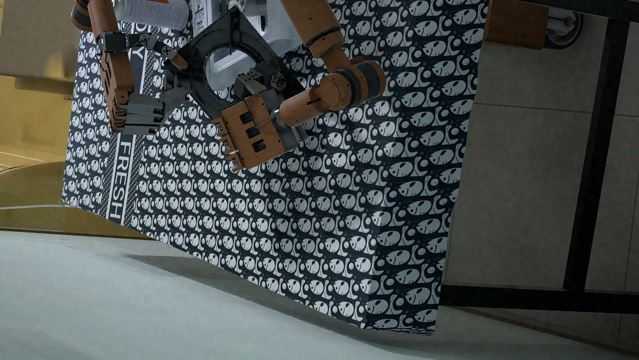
Prompt: What's the depth to the point at column 397, row 2?
[A] 77.7ft
[B] 18.3ft
[C] 37.7ft
[D] 8.9ft
Response: D

Prompt: Which sits in front relative to the camera, the point at column 10, row 58 or the point at column 307, row 115?
[A] the point at column 307, row 115
[B] the point at column 10, row 58
Response: A

Prompt: How far does the point at column 32, row 55 lie from the point of view of this shot?
[A] 106.6ft
[B] 54.8ft
[C] 14.5ft
[D] 28.2ft
Response: C

Prompt: Verify: the point at column 419, row 278 has smaller depth from the camera than the point at column 43, row 130.
[A] No
[B] Yes
Response: B

Prompt: What's the z-distance of the point at column 404, row 292 from the camera?
[A] 26.3ft
[B] 5.2ft
[C] 15.4ft
[D] 9.0ft
Response: D

